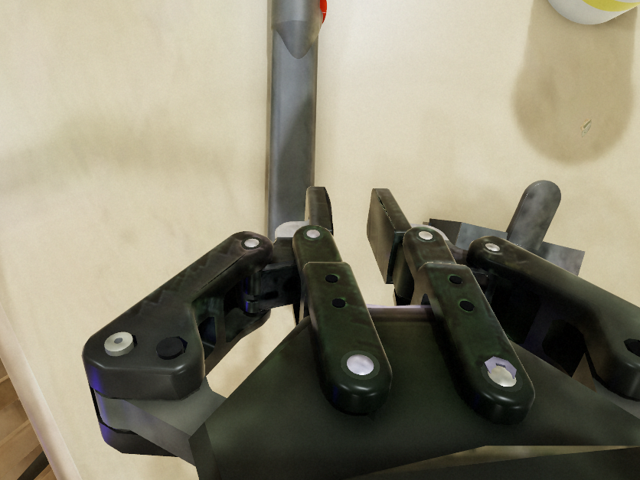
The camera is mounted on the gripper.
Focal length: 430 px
Estimate the camera's range to the spot at (596, 140). I need it in cm.
Answer:
34.2 cm.
Is the spot at (37, 249) nearer the camera than the spot at (422, 308), or is it the reverse?
Answer:
The spot at (422, 308).
Let me know the depth of the spot at (568, 291). I need it in cm.
Answer:
11.1 cm.
How far into the scene is the spot at (628, 40), counting from the camera (cm)?
Answer:
33.7 cm.
What's the camera's distance to the spot at (560, 145) (cm)?
Answer:
33.8 cm.
Compute the depth of the spot at (468, 210) in camera coordinates. I need it in cm.
Answer:
33.5 cm.
Estimate, in the real 3D scene, the distance from the spot at (468, 210) to the spot at (568, 291). I need it in cm.
Answer:
23.3 cm.
